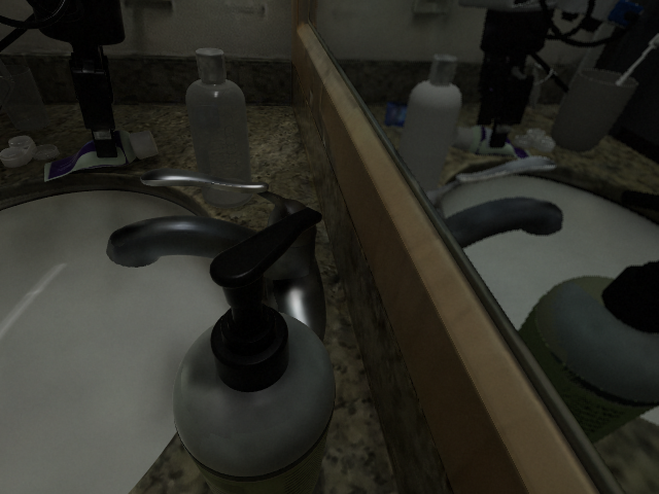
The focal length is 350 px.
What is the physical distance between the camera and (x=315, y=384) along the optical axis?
0.444ft

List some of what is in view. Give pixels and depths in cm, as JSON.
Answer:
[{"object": "translucent bottle", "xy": [219, 99], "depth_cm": 33.5}, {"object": "clear cup", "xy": [18, 90], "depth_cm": 47.9}]

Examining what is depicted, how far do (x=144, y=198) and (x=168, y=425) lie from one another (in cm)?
28.6

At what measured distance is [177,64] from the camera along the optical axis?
1.901 feet

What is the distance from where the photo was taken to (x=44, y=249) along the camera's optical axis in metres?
0.464

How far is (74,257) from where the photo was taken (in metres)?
0.480

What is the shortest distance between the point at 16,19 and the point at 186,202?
0.402m

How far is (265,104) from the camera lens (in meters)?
0.648

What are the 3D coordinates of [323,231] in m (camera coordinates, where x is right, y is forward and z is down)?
(-0.006, 0.396, -0.018)

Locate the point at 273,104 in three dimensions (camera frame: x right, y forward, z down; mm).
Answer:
(-104, 651, -264)

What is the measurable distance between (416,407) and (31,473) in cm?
37.9

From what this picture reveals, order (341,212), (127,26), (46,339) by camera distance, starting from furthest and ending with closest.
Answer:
1. (127,26)
2. (46,339)
3. (341,212)

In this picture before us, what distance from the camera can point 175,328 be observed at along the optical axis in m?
0.465

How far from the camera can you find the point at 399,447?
21.0 cm

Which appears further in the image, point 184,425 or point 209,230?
point 209,230

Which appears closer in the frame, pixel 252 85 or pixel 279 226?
pixel 279 226

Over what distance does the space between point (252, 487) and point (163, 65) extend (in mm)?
637

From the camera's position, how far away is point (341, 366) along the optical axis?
27.5 cm
